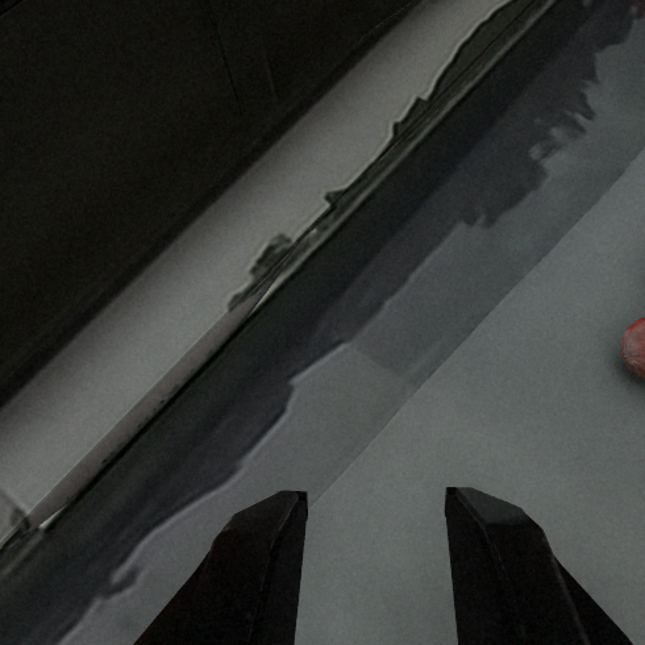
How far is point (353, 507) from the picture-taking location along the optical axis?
17.9 centimetres

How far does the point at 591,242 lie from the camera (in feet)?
0.71

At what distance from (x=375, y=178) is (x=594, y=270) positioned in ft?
0.30

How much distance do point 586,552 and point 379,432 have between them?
0.07 m

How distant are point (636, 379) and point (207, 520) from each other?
5.47 inches

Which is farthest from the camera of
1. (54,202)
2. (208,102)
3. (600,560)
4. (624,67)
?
(624,67)

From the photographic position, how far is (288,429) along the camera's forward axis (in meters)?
0.20

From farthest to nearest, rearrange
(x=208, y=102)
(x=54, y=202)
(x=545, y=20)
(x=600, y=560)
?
(x=545, y=20), (x=208, y=102), (x=54, y=202), (x=600, y=560)

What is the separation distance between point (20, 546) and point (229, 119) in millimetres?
165

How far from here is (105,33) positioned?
0.634 feet

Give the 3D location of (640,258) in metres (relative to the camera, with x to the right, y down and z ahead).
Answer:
(0.111, -0.022, 0.209)

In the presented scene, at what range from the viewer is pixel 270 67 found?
0.25 m

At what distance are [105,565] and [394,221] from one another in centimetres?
15.2

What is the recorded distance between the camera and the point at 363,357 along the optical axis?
0.21m

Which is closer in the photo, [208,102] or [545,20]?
[208,102]

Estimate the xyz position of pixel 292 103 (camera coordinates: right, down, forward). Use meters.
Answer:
(-0.011, -0.092, 0.274)

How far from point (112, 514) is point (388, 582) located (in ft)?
0.28

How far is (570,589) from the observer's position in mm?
73

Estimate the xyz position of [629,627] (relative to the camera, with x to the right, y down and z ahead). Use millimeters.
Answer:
(80, 79, 149)

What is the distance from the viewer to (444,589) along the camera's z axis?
6.38 inches

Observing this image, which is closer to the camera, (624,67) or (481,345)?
(481,345)

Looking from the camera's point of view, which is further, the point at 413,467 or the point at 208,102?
the point at 208,102

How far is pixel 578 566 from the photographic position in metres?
0.16
